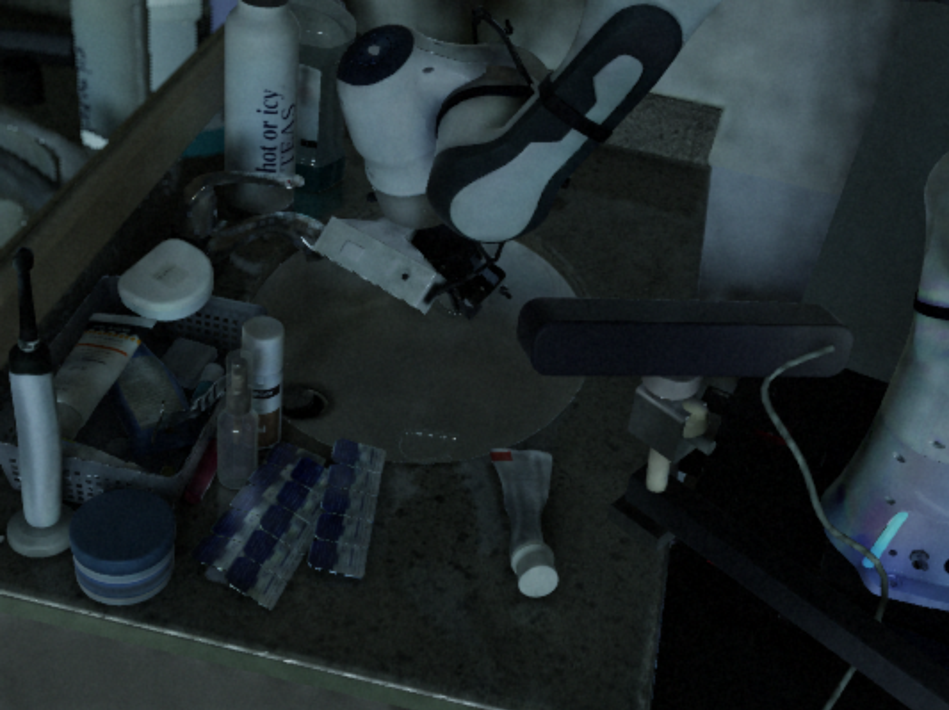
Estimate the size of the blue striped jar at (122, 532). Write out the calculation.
Actual span ≈ 8.5 cm
Edges: (122, 489), (122, 604)
Span in pixels = 604 - 489 = 115 px
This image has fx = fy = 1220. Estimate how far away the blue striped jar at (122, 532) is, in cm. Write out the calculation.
Depth = focal length × actual span / span in pixels = 1220 × 8.5 / 115 = 90.2 cm
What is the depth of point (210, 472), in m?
1.003
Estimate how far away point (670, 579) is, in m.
1.164
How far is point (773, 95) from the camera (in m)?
1.518
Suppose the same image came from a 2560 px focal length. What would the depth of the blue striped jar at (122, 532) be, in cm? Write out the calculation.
Depth = focal length × actual span / span in pixels = 2560 × 8.5 / 115 = 189.2 cm
